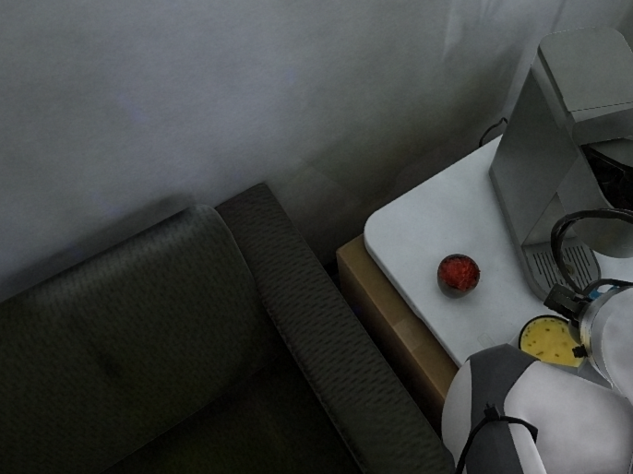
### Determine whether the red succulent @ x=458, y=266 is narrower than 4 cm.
no

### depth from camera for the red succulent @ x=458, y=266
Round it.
75 cm

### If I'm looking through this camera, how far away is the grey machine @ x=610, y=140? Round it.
53 cm

